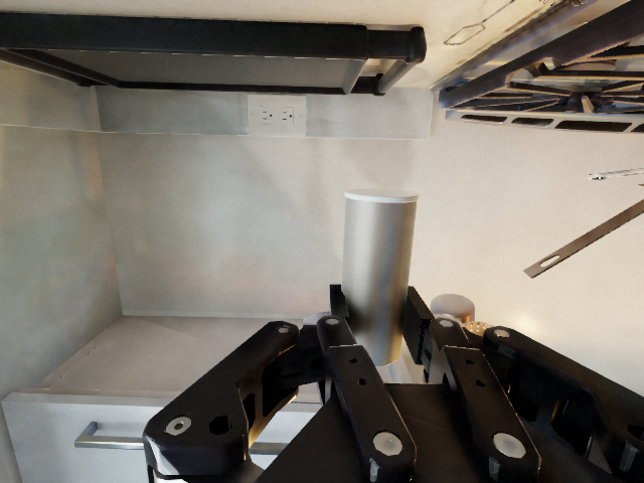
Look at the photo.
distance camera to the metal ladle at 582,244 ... 27.5 cm.
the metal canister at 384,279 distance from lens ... 13.9 cm.
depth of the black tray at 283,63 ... 39.6 cm.
